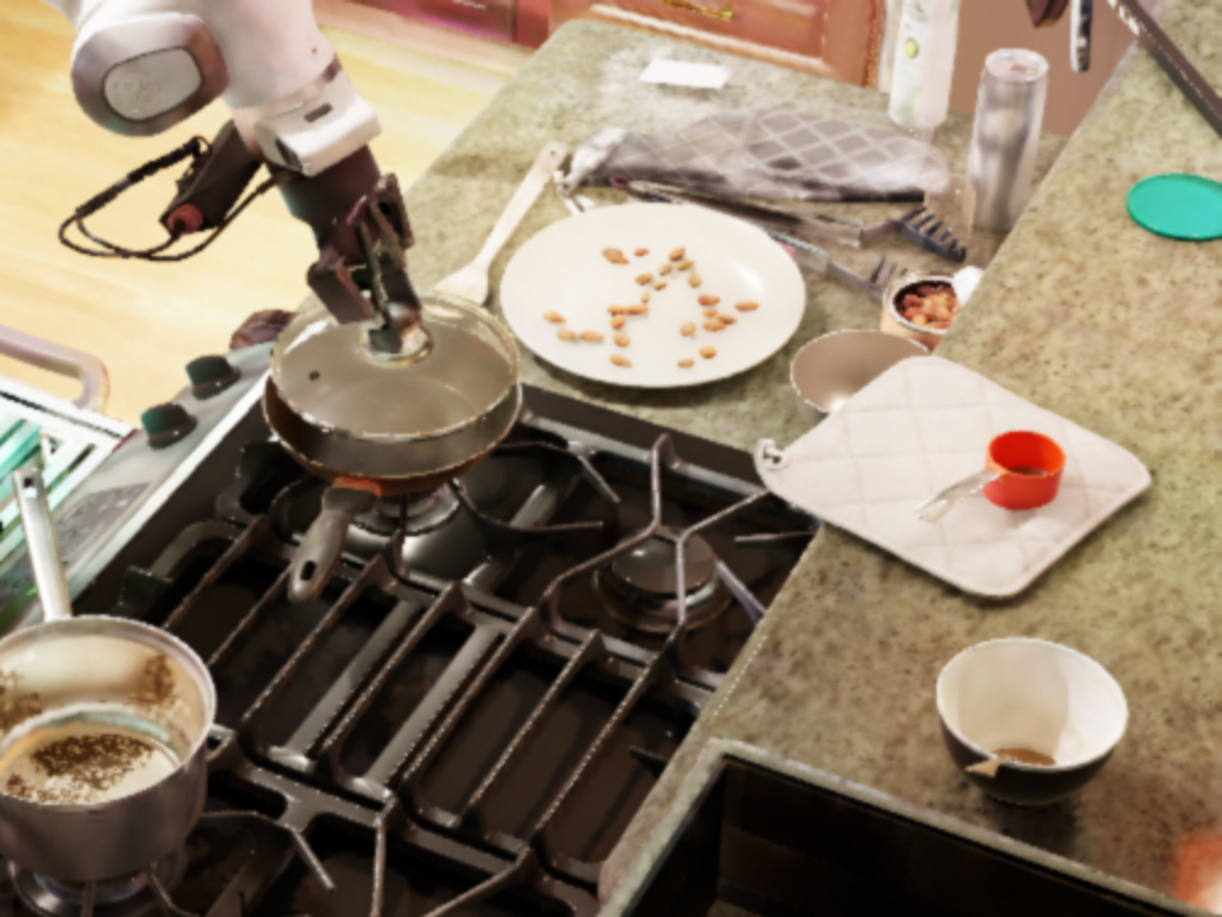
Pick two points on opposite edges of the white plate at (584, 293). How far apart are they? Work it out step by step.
Physical size ≈ 25.9 cm
Edge pixels: (500, 295), (804, 295)
Size in pixels = 804 - 500 = 304 px
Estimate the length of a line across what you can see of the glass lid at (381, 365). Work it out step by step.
Physical size ≈ 19.0 cm
Edge pixels: (270, 365), (518, 365)
Size in pixels = 518 - 270 = 248 px
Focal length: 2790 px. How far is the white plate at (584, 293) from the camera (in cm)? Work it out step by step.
Distance = focal length × physical size / size in pixels = 2790 × 25.9 / 304 = 237.7 cm
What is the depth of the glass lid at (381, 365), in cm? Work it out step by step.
Distance = focal length × physical size / size in pixels = 2790 × 19.0 / 248 = 213.8 cm
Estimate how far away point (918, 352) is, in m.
2.25
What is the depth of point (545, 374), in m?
2.34
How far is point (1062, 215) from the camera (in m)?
2.19
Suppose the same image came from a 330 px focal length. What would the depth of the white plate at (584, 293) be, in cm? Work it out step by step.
Distance = focal length × physical size / size in pixels = 330 × 25.9 / 304 = 28.1 cm
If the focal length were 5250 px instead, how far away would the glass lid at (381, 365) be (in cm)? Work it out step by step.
Distance = focal length × physical size / size in pixels = 5250 × 19.0 / 248 = 402.2 cm
